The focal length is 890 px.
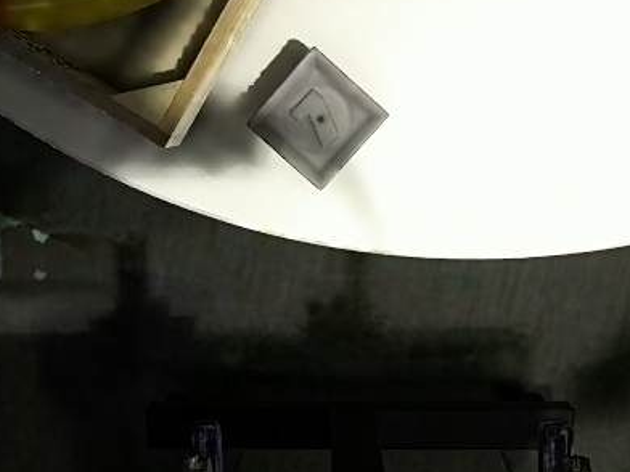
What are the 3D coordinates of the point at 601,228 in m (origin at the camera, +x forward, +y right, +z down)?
(0.536, 0.170, -0.004)

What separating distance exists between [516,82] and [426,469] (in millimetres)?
928

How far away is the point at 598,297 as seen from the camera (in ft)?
4.247

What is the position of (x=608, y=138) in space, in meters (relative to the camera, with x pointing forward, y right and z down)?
(0.529, 0.170, -0.056)

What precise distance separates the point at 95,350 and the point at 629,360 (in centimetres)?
78.8

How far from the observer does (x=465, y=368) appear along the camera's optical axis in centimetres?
131.5

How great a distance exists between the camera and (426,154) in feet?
1.745

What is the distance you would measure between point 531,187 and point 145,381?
91.7 centimetres

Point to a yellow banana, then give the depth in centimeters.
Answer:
(47,5), 47.0 centimeters

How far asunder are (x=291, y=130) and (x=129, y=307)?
2.909 feet

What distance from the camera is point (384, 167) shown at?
53.3cm

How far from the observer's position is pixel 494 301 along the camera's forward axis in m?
1.298

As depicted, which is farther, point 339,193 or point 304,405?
point 304,405

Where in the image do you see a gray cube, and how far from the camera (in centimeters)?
[306,137], 48.1 centimeters

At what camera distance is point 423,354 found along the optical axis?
131.3 centimetres

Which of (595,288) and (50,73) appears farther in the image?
(595,288)

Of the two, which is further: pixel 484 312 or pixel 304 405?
pixel 484 312

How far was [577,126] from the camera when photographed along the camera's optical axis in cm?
52.8

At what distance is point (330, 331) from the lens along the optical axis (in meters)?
1.310
